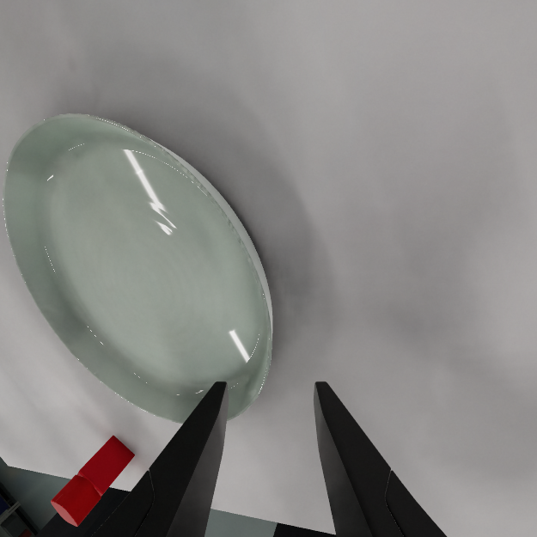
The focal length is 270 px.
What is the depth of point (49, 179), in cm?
16.2
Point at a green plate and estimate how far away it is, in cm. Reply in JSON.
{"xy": [100, 235], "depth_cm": 16.6}
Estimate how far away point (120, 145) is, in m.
0.14
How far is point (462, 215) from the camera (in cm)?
9.4
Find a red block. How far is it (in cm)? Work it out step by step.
Location: (74, 513)
Endpoints: (80, 469), (104, 491)
Size in pixels = √((104 − 80)² + (491 − 469)²) = 33 px
True size ≈ 3.0 cm
Distance = focal length × true size / size in pixels = 270 × 3.0 / 33 = 24.5 cm
